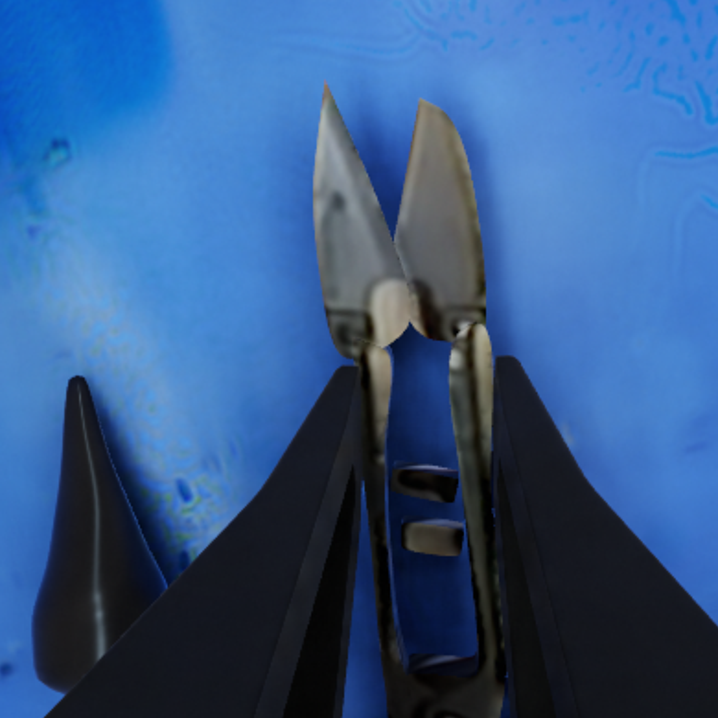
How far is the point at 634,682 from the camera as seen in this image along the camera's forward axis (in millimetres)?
67

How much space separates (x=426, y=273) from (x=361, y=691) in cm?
8.1

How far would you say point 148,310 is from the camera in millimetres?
152

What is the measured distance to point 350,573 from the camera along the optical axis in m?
0.124

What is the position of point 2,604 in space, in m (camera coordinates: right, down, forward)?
(-0.065, 0.045, 0.164)

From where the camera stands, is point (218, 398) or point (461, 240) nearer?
point (461, 240)

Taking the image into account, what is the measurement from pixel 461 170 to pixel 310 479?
2.16 inches

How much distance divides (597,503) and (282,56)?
9.3 cm

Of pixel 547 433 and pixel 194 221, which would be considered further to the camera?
pixel 194 221

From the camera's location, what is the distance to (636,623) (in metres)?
0.073

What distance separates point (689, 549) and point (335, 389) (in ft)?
0.244

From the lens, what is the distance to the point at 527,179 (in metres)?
0.140

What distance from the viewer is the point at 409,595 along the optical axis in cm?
15.5

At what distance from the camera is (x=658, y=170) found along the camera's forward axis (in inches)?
5.39

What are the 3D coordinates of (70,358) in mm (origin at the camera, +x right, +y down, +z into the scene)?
(-51, 0, 155)

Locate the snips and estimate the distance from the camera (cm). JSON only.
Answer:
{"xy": [354, 253], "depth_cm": 12.9}

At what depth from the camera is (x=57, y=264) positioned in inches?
5.99

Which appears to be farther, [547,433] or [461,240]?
[461,240]
